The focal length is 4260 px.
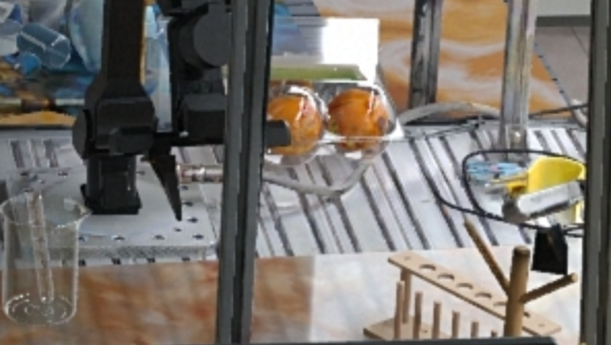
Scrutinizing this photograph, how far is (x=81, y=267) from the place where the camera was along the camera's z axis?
4.787m

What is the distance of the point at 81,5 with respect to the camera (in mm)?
5543

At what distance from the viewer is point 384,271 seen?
482.0 centimetres

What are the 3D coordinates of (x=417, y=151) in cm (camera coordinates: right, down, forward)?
(13.6, -2.5, 514.5)

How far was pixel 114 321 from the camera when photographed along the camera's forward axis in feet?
15.309

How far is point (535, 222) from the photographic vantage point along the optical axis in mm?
4970

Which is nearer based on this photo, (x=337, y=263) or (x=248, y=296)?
(x=248, y=296)

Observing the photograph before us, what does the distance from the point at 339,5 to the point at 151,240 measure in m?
1.074

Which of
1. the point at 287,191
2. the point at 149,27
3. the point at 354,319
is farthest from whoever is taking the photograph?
the point at 149,27

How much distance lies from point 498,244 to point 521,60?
30.4 cm

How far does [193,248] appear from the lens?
482.6 centimetres

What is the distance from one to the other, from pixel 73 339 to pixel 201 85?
0.340 metres

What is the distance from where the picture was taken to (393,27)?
5.766 m

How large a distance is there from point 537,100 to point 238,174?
5.606 feet

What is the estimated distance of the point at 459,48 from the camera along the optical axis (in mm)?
5710

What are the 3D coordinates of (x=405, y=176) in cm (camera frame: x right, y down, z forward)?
(11.9, 0.5, 506.7)

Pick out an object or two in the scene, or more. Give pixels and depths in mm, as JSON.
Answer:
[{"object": "clear glass beaker", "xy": [27, 259], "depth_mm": 4606}, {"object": "wooden mug stand", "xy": [517, 292], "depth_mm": 4038}, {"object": "wooden test tube rack", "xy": [409, 265], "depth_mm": 4637}]

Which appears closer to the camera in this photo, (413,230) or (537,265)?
(537,265)
